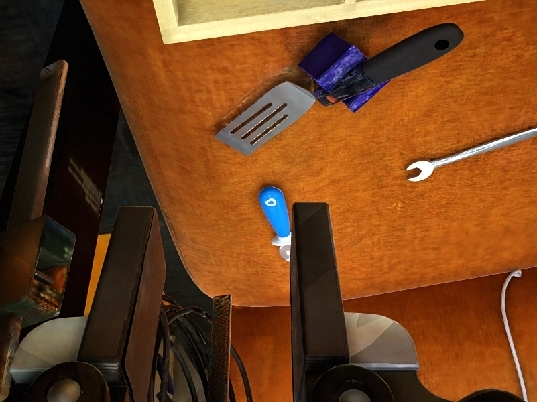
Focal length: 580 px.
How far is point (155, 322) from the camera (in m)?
0.118
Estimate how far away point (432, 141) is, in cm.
54.4
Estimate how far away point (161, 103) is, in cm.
51.7
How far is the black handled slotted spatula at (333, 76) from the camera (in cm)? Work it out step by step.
Physical size ≈ 5.9 cm
Endpoints: (314, 46), (355, 111)
Apparent size = √((355 - 314)² + (111 - 46)²) = 77 px
Depth = focal length × physical size / apparent size = 580 × 5.9 / 77 = 44.4 cm
